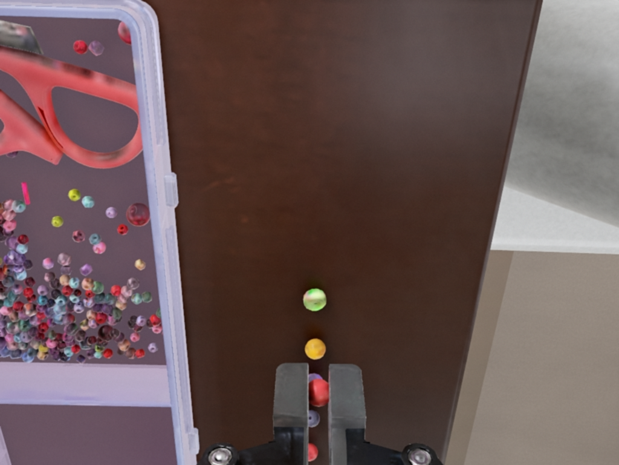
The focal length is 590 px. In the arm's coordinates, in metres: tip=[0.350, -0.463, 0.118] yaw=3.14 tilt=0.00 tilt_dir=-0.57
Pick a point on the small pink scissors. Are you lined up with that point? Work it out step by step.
Small pink scissors: pixel (37, 82)
Spot straight below the gripper: (317, 305)
Gap right in the image: about -0.069 m
Gap up in the image: about 0.071 m
Image right, in the arm's axes = (cos(yaw), sin(yaw)) = (cos(3.14), sin(3.14)) = (-1.000, 0.002)
Image up, in the arm's axes = (-sin(yaw), cos(yaw)) = (-0.002, -1.000)
Move = gap right * image right + gap up * image up = -0.069 * (-1.000, 0.002) + 0.071 * (-0.002, -1.000) = (0.069, -0.071) m
New position = tip + move = (0.350, -0.463) + (0.069, -0.071) = (0.419, -0.534) m
Distance to move = sqrt(0.069^2 + (-0.071)^2) = 0.099 m
Lined up (within 0.02 m)? 0.099 >= 0.02, so no
